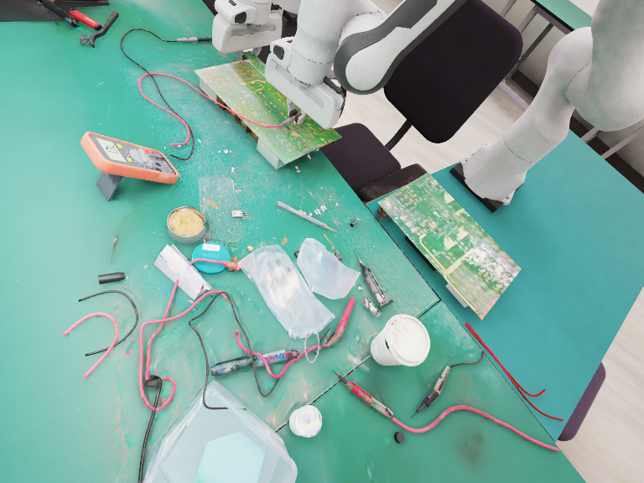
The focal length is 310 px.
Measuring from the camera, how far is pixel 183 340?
0.487m

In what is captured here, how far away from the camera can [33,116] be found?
606 mm

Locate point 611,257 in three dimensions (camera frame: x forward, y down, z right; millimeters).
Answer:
(951, 50, 883)

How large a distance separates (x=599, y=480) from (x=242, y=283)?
186.4 cm

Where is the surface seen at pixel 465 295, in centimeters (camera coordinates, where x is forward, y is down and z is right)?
(65.7, 11.4, 30.3)

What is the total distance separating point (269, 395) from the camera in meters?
0.484

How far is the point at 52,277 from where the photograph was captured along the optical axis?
0.477m

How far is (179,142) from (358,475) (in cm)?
70.5

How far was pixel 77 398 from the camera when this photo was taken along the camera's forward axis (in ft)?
1.357

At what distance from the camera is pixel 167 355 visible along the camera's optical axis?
469 mm

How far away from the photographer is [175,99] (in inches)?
29.22

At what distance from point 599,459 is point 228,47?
86.66 inches

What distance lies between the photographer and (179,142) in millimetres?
680

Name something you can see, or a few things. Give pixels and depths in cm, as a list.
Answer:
- translucent plastic bag [329,285]: 58.8 cm
- green circuit board [471,268]: 70.1 cm
- orange multimeter [119,157]: 51.6 cm

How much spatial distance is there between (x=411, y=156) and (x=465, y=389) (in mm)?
1837

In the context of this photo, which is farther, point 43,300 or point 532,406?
point 532,406

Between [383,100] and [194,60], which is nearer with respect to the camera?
[194,60]

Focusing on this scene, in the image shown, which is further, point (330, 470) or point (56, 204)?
point (56, 204)
